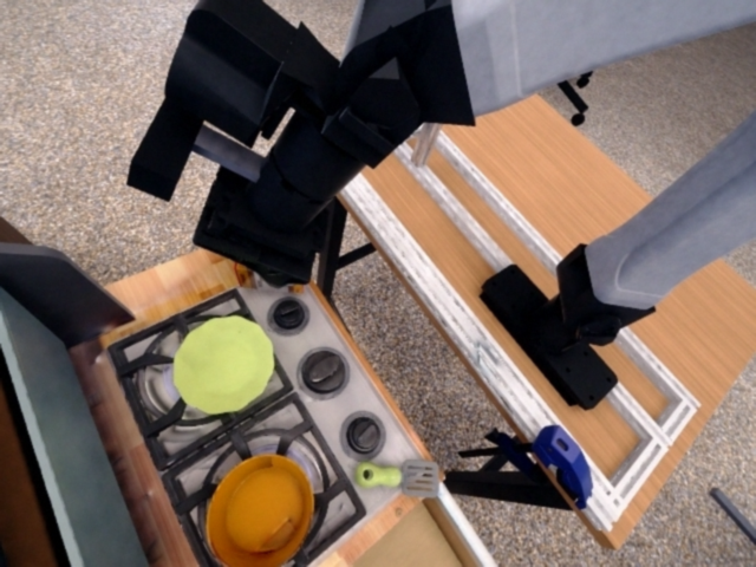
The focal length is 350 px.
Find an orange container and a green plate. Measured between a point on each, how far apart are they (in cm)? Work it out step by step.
Orange container: at (265, 494), depth ≈ 31.3 cm
Green plate: at (233, 378), depth ≈ 35.1 cm
Offset across the image ≈ 10.3 cm
Depth offset = 35.1 − 31.3 = 3.8 cm
Distance = √(offset across the image² + depth offset²) = √(10.3² + 3.8²) = 11.0 cm
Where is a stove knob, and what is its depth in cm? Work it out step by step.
Position in the image: (319, 364)
Opposite edges: (308, 387), (339, 356)
Span in the image = √((339 − 308)² + (387 − 356)²) = 44 px
True span ≈ 4.6 cm
Depth = focal length × true span ÷ span in the image = 350 × 4.6 ÷ 44 = 36.6 cm
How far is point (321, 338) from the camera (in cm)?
41.2
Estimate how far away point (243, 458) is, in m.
0.325
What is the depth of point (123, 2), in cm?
147.2
